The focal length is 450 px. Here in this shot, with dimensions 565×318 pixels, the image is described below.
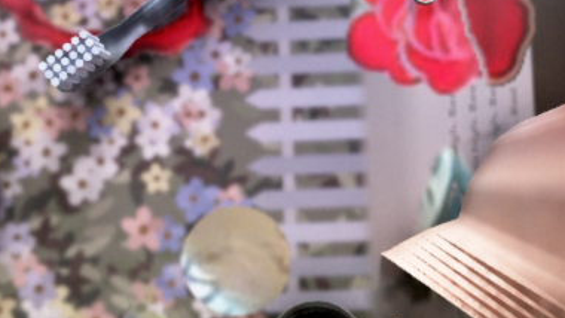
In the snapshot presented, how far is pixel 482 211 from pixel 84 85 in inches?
4.20

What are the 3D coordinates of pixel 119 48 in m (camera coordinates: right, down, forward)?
(-0.043, -0.029, 0.122)

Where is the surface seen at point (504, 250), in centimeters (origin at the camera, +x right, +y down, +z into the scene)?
(3.9, 1.6, 7.7)

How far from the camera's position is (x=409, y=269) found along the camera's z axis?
4.06 inches

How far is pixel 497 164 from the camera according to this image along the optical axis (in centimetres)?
10.3

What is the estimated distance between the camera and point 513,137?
101 millimetres

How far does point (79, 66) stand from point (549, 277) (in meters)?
0.111

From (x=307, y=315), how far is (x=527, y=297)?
0.209 feet

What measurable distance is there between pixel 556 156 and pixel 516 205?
12mm

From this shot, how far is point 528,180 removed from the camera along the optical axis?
3.04 inches

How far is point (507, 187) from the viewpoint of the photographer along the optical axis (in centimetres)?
8.6

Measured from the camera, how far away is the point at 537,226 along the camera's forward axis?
68 mm

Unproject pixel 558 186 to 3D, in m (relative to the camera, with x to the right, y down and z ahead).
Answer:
(0.041, 0.004, 0.064)

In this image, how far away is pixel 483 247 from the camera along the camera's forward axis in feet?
0.277

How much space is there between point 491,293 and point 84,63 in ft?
0.348

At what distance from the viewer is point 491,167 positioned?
106 mm

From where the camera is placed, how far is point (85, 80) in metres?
0.123

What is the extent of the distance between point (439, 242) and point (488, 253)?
0.072ft
